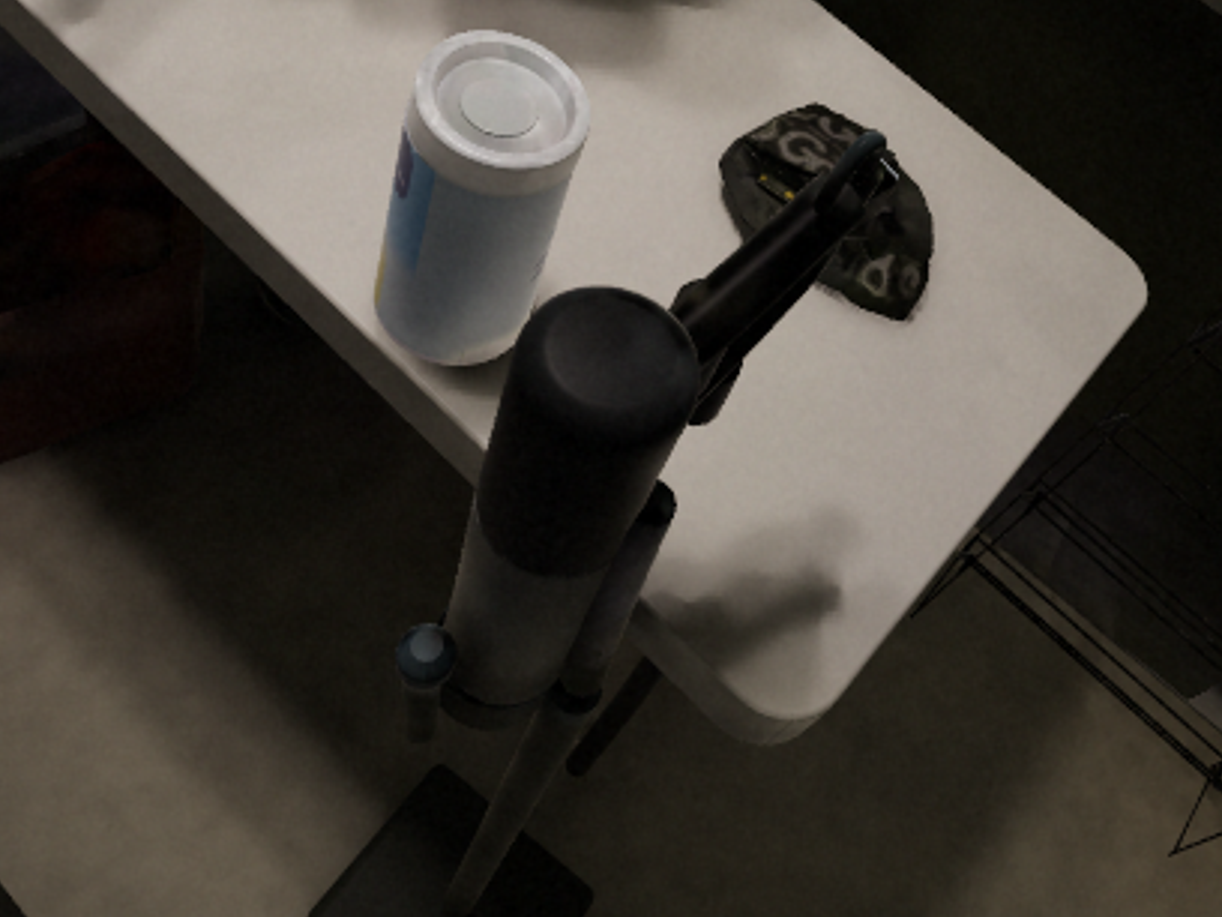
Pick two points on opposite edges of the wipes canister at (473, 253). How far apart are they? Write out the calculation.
True size ~ 10.3 cm
Endpoints: (386, 227), (541, 274)
Apparent size = sqrt((541 - 386)**2 + (274 - 227)**2) = 162 px
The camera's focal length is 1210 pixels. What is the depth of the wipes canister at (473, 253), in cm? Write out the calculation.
Distance from the camera = focal length * true size / apparent size = 1210 * 10.3 / 162 = 76.9 cm
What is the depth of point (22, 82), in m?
1.584
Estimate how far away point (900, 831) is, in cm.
165.2
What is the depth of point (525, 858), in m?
1.425
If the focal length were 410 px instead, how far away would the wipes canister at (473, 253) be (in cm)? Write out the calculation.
Distance from the camera = focal length * true size / apparent size = 410 * 10.3 / 162 = 26.1 cm
